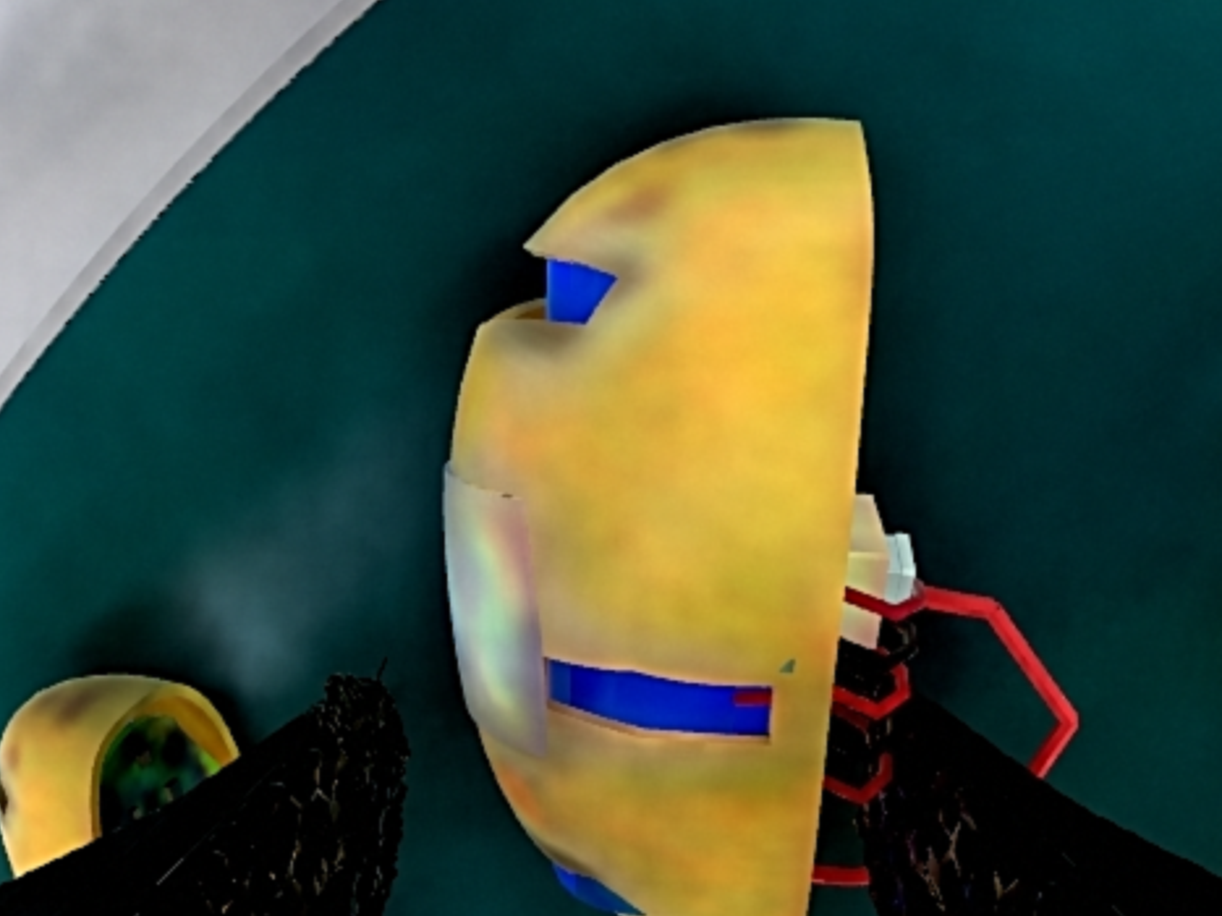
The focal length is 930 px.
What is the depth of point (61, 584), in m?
0.102
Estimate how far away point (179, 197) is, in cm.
8.9
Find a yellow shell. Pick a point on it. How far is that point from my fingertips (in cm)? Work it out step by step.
Where the fingertips would meet: at (628, 729), depth ~ 9.8 cm
Yellow shell: at (718, 611), depth ~ 7.4 cm
Forward = object depth - fingertip depth = 7.4 - 9.8 = -2.4 cm
Right of the fingertips ~ 0.9 cm
Down from the fingertips ~ -1.8 cm
Straight-line distance = sqrt(forward**2 + right**2 + down**2) = sqrt((-2.4)**2 + 0.9**2 + (-1.8)**2) = 3.1 cm
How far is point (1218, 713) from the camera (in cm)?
11.5
